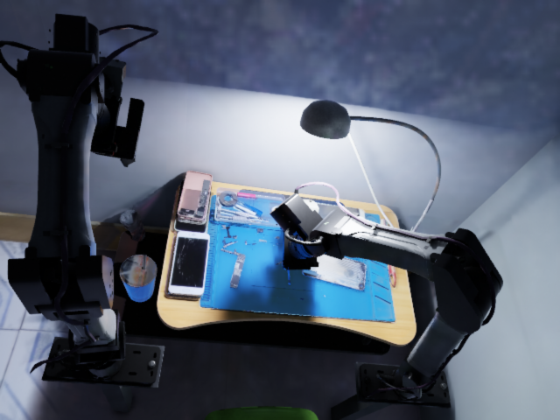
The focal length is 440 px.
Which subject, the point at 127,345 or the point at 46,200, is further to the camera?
the point at 127,345

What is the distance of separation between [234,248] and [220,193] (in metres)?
0.147

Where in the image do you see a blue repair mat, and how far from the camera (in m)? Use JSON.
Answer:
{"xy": [262, 287], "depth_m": 1.007}

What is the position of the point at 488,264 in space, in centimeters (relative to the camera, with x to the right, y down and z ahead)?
(31.2, 8.2, 65.6)

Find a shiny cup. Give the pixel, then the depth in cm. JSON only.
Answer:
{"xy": [135, 283], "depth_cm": 109.1}

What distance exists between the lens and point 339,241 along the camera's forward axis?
0.753 metres

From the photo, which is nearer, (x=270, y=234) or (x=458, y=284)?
(x=458, y=284)

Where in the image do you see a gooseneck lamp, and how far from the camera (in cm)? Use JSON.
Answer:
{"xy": [317, 122], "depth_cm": 73.9}

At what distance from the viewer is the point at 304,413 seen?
110.2 centimetres

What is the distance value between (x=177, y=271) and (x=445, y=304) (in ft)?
1.872

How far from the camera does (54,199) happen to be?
0.471m

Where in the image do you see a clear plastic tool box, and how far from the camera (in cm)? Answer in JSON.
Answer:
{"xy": [260, 204], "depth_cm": 111.8}

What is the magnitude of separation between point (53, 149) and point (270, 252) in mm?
647

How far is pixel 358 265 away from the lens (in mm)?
1091

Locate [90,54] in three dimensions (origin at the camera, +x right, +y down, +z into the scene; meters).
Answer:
(-0.221, -0.181, 0.511)

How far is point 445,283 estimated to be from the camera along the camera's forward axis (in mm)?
622

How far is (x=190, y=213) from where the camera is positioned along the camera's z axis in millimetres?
1042

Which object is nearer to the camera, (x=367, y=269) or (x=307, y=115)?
(x=307, y=115)

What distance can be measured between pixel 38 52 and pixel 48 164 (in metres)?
0.129

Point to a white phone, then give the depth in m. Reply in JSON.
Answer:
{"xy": [185, 257], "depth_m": 0.990}

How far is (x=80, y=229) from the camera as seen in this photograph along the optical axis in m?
0.475

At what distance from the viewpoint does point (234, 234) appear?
106.6 centimetres
